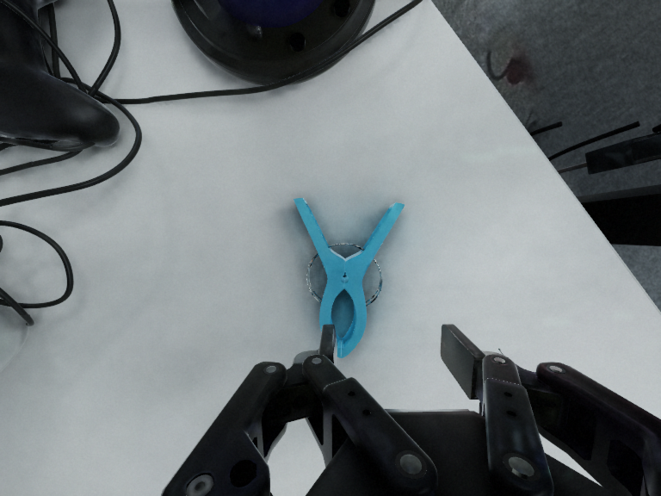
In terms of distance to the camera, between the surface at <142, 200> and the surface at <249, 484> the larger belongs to the surface at <142, 200>.
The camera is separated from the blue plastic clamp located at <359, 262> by 19.6 cm.
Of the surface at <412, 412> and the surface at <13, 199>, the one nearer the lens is the surface at <412, 412>.
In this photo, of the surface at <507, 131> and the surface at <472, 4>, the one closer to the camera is the surface at <507, 131>.
